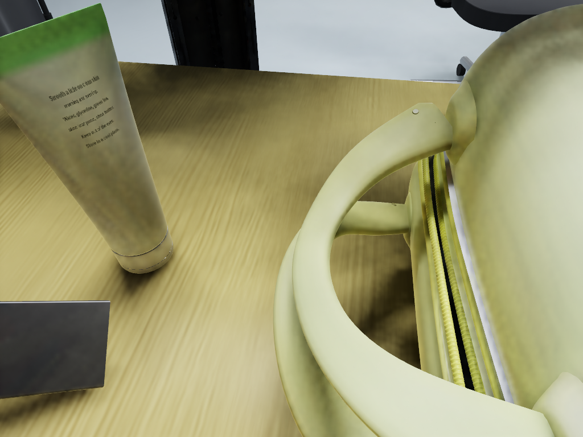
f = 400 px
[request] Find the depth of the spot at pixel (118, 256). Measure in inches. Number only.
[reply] 10.0
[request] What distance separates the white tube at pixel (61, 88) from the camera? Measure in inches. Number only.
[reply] 7.0
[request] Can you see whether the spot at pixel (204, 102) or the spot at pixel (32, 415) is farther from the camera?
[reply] spot at pixel (204, 102)
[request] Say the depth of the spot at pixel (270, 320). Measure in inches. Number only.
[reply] 9.5
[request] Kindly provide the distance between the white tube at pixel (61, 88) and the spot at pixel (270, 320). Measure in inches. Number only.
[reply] 6.3
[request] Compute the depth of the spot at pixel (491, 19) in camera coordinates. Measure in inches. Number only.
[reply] 49.8
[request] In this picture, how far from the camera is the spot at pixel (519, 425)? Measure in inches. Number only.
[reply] 3.6
